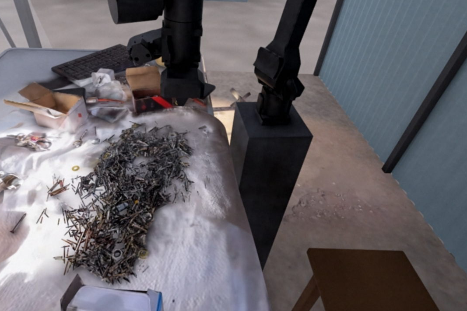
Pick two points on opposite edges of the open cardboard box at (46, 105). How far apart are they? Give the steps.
Real size ≈ 8.0 cm
Endpoints: (40, 126), (51, 90)
Apparent size = √((51 - 40)² + (126 - 90)²) = 38 px
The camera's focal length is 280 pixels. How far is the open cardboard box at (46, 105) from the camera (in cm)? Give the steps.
Distance from the camera = focal length · real size / apparent size = 280 · 8.0 / 38 = 58.9 cm
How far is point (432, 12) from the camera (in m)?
1.474
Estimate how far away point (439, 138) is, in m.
1.405
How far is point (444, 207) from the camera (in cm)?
136.7
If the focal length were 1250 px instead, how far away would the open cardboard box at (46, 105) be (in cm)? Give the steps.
Distance from the camera = focal length · real size / apparent size = 1250 · 8.0 / 38 = 263.2 cm
